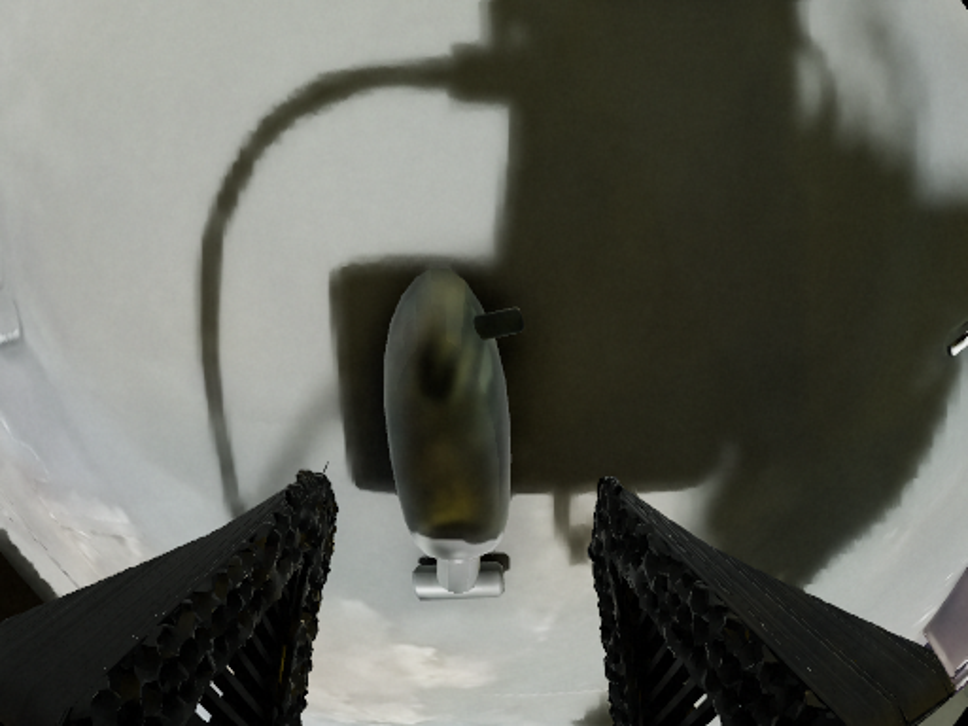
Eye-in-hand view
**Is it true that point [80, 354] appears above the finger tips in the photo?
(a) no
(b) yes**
b

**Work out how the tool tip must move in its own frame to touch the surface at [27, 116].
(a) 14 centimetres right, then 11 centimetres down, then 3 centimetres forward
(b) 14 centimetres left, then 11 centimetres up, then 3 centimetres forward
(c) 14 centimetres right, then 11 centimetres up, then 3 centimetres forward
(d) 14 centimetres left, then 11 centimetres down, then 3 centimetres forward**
b

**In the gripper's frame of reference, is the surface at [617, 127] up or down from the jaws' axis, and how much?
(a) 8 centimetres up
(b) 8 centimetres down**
a

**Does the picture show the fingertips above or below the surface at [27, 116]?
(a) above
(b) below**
b

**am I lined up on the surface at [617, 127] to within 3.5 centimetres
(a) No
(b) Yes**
a

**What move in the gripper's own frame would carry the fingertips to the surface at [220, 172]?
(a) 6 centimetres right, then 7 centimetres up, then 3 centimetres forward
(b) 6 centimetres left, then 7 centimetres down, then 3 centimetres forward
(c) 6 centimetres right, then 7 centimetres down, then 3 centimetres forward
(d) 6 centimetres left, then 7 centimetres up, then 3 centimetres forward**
d

